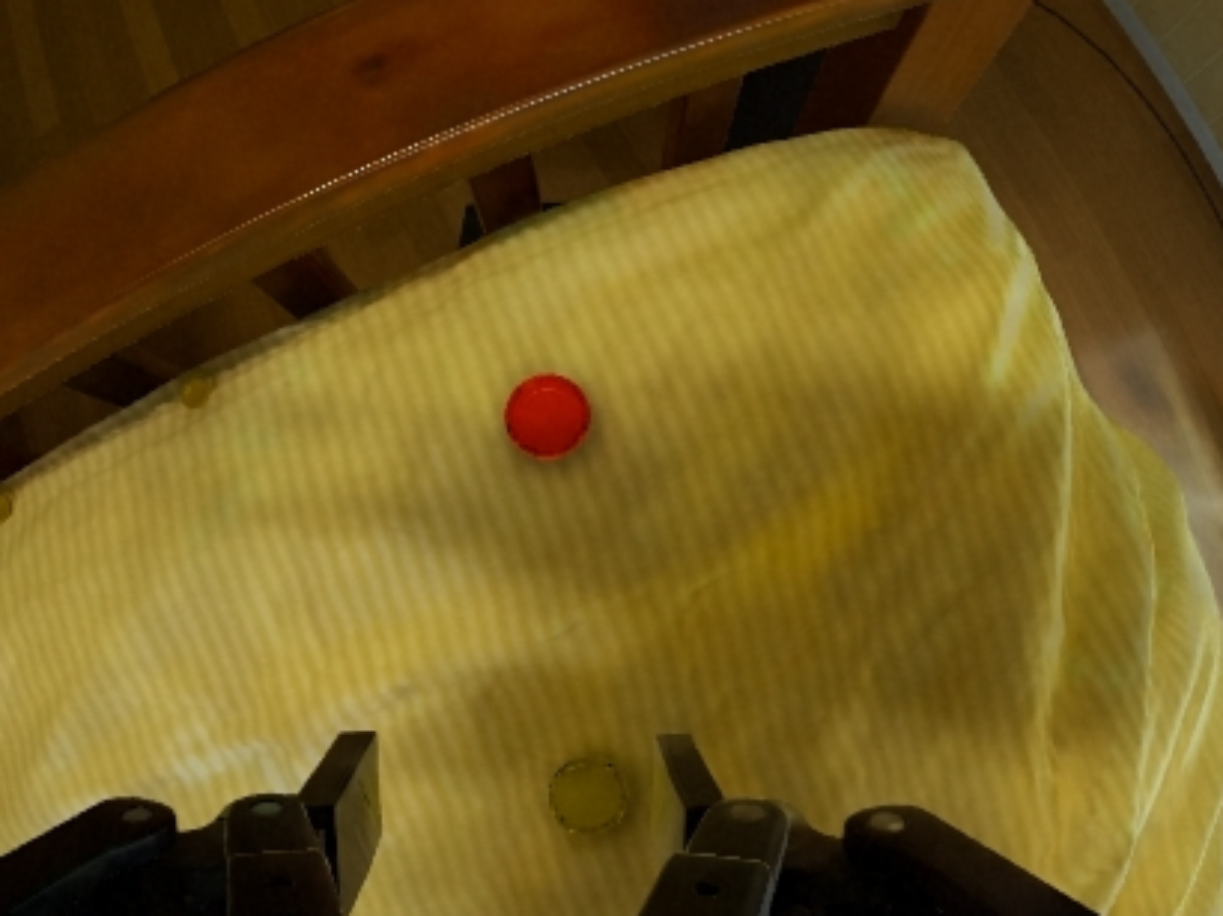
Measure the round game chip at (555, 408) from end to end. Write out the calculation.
Real size ≈ 3.2 cm
Opposite edges: (517, 447), (578, 386)
Size in the image = √((578 - 517)² + (447 - 386)²) = 86 px
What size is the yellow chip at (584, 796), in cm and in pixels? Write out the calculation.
Real size ≈ 3.1 cm
Opposite edges: (549, 796), (628, 796)
Size in the image = 628 - 549 = 79 px
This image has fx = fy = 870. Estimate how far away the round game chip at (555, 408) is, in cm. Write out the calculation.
Distance = focal length · real size / size in the image = 870 · 3.2 / 86 = 32.4 cm
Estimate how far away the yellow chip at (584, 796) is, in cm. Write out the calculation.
Distance = focal length · real size / size in the image = 870 · 3.1 / 79 = 34.1 cm
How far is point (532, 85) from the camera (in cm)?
24.2
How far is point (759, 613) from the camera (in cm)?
32.6
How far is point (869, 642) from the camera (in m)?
0.311
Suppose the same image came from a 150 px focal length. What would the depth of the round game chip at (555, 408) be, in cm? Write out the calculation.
Distance = focal length · real size / size in the image = 150 · 3.2 / 86 = 5.6 cm
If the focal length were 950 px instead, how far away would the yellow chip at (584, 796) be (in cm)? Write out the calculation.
Distance = focal length · real size / size in the image = 950 · 3.1 / 79 = 37.3 cm
